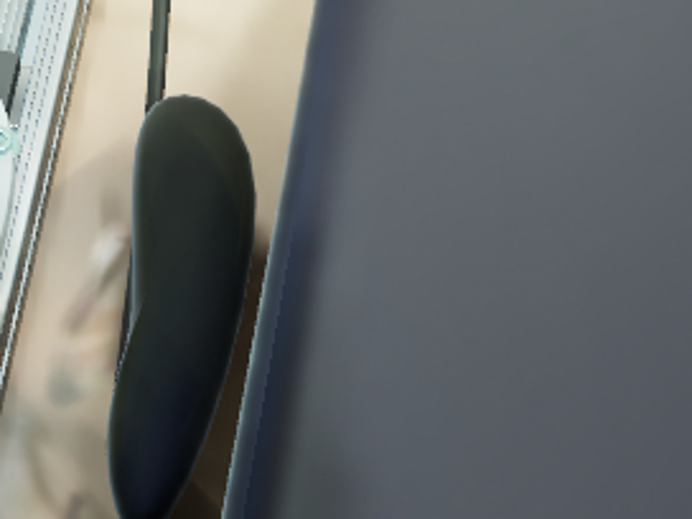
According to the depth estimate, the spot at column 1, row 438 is 820 mm from the camera.
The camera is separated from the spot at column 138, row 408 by 739 mm.
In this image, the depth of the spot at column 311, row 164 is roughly 660 mm.
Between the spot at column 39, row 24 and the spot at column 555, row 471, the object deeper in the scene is the spot at column 39, row 24.
